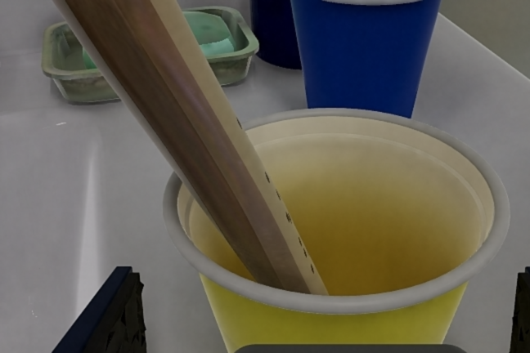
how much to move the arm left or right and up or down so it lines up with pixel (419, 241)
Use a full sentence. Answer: To face pixel (419, 241) head-on, the hand should translate 2.5 cm to the right and 1.1 cm up.
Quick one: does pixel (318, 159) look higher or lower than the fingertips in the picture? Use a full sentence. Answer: Pixel (318, 159) is higher in the picture.
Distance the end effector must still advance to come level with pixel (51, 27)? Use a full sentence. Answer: Measured along the approach axis, the fingertips are short of pixel (51, 27) by 25.4 cm.
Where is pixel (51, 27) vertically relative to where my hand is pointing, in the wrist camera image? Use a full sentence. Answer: Aligning the fingers with pixel (51, 27), as seen in the wrist camera, takes a vertical move of 4.5 cm up.
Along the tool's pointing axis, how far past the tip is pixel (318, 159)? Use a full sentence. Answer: The remaining forward travel before the fingers are even with pixel (318, 159) is 3.1 cm.
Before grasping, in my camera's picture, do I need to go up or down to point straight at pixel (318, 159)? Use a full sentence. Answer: Seen from the hand camera, aiming at pixel (318, 159) calls for a shift up.
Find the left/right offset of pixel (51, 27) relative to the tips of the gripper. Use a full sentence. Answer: Taken left-right from the claw, pixel (51, 27) is located 15.7 cm to the left.
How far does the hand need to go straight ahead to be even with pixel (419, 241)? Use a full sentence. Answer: Moving straight along its axis, the tool tip reaches the level of pixel (419, 241) after 2.2 cm.
